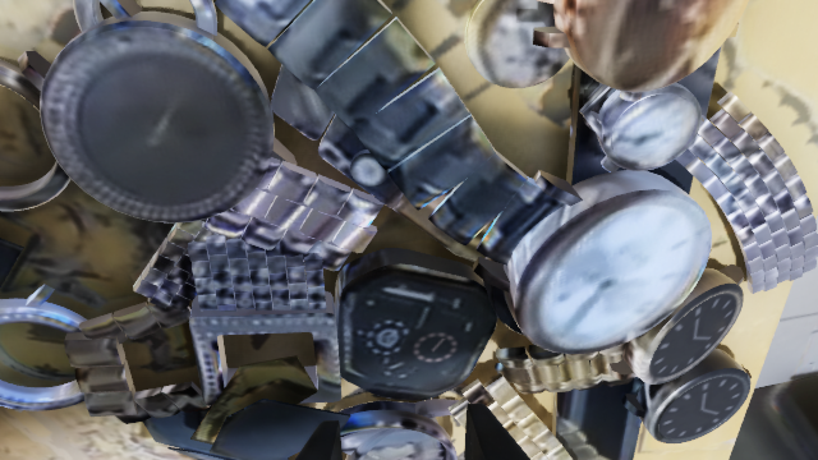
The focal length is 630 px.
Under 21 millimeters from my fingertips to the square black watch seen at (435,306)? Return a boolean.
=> false
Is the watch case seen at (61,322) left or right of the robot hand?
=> left
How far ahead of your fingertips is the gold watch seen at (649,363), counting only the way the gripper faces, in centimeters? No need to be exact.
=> 4 centimeters
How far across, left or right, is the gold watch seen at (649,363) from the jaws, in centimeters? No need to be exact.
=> right 6 centimeters
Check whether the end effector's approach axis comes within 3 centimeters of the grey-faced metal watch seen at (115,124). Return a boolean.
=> false
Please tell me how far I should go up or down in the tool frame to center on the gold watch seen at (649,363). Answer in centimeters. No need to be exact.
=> down 2 centimeters
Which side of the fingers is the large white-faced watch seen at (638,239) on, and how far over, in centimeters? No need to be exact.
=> right 5 centimeters
